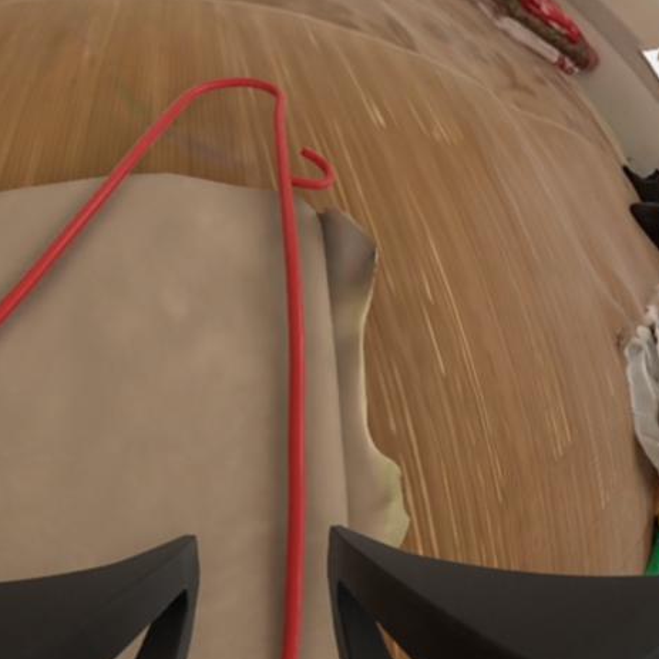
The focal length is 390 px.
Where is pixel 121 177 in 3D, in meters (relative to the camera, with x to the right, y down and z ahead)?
(-0.091, -0.066, 0.144)

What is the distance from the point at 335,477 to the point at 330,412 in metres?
0.03

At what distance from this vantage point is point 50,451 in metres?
0.10

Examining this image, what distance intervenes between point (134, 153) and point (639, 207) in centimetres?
97.5

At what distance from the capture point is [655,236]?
0.68 m

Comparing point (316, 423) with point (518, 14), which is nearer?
point (316, 423)

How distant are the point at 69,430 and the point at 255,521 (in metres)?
0.07

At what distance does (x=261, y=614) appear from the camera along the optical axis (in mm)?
114

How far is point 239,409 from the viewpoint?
0.14m

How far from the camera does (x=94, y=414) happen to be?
11.5 centimetres

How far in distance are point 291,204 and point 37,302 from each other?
115 mm

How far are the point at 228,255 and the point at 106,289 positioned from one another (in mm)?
53

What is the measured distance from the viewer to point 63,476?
0.343 feet

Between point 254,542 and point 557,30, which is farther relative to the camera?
point 557,30

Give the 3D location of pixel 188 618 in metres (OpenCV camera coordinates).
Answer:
(-0.027, 0.064, 0.064)

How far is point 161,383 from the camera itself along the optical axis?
5.04 inches

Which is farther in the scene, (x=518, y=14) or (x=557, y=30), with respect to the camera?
(x=557, y=30)

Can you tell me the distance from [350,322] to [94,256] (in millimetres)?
112

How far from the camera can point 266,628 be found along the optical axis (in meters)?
0.11

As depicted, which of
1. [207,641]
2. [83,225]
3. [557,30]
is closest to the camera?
[207,641]

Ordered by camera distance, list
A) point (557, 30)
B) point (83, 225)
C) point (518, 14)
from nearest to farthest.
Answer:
point (83, 225) < point (518, 14) < point (557, 30)

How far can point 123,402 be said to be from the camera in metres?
0.12

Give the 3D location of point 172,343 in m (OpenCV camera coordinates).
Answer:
(-0.057, 0.006, 0.134)
